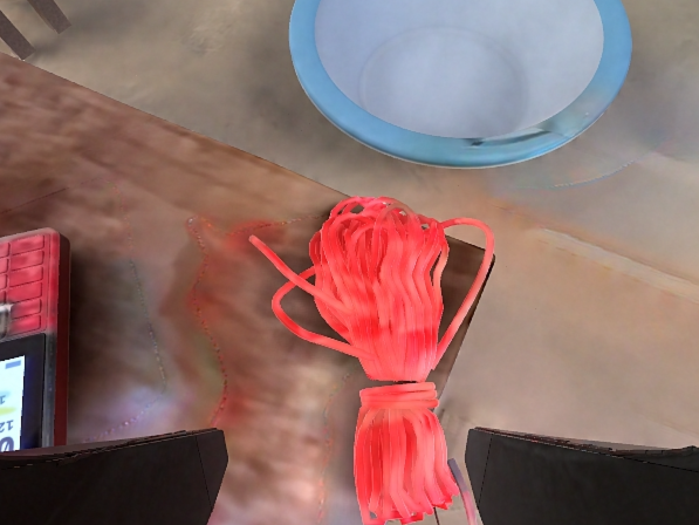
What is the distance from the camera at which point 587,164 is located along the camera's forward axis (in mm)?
561

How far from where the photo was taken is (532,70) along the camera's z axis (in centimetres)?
59.7

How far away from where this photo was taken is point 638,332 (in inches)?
18.61

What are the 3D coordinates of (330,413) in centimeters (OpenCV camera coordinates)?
(-0.8, 6.6, 17.6)

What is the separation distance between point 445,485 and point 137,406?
0.443ft

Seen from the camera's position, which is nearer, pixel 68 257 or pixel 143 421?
pixel 143 421

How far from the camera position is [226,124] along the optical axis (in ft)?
2.042

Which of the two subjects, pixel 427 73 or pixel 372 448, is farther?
pixel 427 73

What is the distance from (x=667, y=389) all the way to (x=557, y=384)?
122 millimetres

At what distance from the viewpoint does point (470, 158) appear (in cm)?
43.4

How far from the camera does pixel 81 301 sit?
0.201 meters

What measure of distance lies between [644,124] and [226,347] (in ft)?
2.197

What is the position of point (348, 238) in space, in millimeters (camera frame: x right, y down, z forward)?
(0, -11, 181)

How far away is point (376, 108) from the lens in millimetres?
611

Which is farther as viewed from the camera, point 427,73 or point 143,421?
point 427,73

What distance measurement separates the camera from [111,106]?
248 millimetres

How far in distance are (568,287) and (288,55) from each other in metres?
0.553
